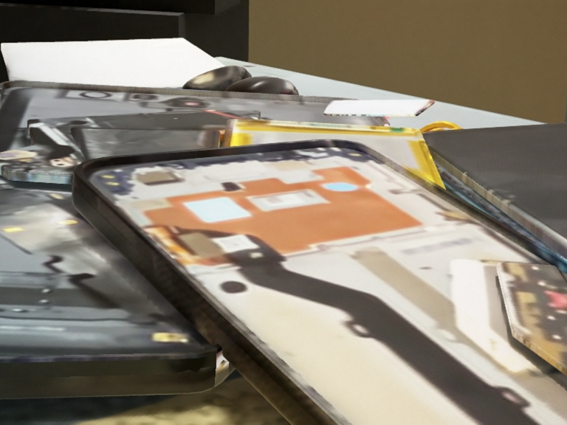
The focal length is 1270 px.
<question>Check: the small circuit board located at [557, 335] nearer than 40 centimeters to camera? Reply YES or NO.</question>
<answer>YES</answer>
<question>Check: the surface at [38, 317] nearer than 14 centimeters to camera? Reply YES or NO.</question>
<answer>NO</answer>
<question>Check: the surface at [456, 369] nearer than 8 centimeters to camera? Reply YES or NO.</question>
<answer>NO</answer>
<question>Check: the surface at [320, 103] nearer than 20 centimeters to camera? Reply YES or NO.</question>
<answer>NO</answer>
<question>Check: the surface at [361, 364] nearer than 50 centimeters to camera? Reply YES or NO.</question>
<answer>YES</answer>
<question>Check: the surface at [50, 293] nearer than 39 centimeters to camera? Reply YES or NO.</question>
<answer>YES</answer>
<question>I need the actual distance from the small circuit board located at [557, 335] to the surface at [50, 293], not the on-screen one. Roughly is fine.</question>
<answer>About 8 centimeters</answer>
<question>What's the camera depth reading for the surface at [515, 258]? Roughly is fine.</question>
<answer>About 23 centimeters</answer>
